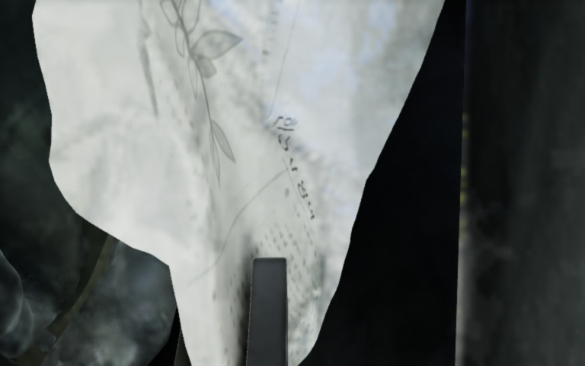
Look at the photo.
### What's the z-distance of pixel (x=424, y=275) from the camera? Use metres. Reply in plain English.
Depth: 0.37 m.

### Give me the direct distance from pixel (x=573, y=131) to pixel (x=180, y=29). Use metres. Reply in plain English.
Straight line: 0.13 m.

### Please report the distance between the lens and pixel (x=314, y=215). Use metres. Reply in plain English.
I'd say 0.18 m.

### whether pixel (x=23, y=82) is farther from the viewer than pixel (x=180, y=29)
Yes.

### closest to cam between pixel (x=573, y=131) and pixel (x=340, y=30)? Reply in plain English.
It's pixel (x=340, y=30).

